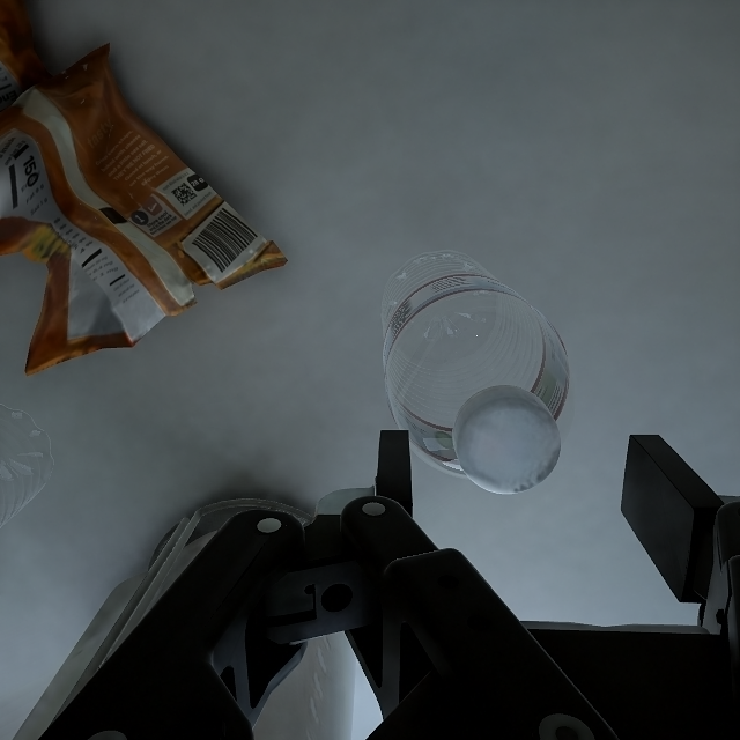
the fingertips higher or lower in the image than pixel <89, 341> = lower
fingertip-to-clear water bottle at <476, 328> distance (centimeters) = 4.7
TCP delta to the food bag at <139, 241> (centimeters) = left: 14.5 / up: 3.6 / forward: 14.8
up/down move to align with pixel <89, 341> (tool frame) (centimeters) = down: 1.0
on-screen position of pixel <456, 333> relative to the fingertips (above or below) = above
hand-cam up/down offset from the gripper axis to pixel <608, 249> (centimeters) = up: 2.6
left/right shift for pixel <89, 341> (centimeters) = left: 17.2
